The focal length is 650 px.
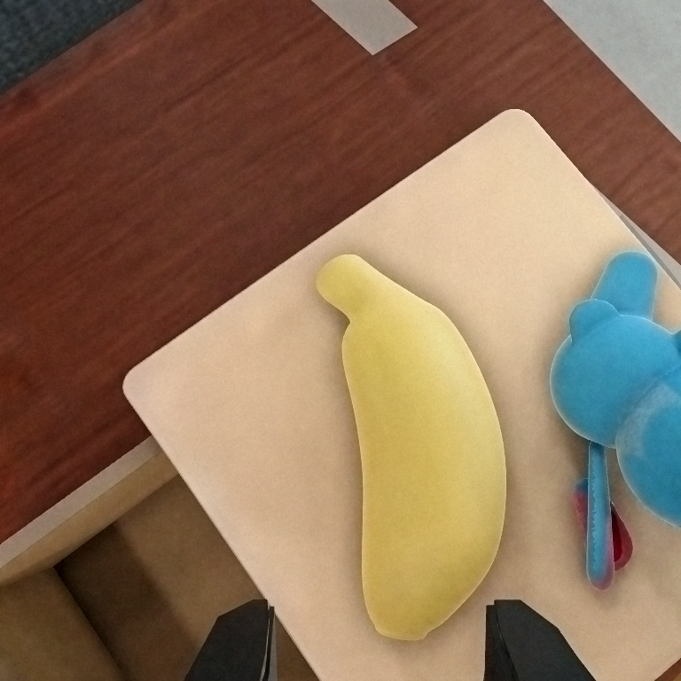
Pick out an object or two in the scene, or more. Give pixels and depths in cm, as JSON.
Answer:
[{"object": "yellow banana", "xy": [429, 374], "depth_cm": 15.9}, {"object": "blue plush toy", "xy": [635, 356], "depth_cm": 15.5}]

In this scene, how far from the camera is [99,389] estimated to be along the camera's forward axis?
0.935 feet

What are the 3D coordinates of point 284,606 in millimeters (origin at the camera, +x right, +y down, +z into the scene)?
(-15, 71, 174)

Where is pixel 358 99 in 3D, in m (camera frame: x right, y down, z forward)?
(0.009, -0.116, 0.313)

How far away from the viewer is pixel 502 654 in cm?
11.5

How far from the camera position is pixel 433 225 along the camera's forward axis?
0.196m

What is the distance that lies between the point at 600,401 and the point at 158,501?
0.186 meters

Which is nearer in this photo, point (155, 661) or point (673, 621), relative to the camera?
point (673, 621)

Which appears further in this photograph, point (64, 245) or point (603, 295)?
point (64, 245)

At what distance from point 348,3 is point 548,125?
116 millimetres

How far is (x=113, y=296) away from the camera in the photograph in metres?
0.293

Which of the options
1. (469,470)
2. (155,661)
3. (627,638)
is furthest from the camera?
(155,661)

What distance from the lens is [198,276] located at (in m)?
0.296

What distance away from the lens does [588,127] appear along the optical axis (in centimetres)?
31.4

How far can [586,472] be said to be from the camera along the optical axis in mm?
183

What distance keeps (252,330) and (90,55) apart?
0.207m

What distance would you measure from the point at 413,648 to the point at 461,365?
0.077 m

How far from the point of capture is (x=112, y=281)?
294mm
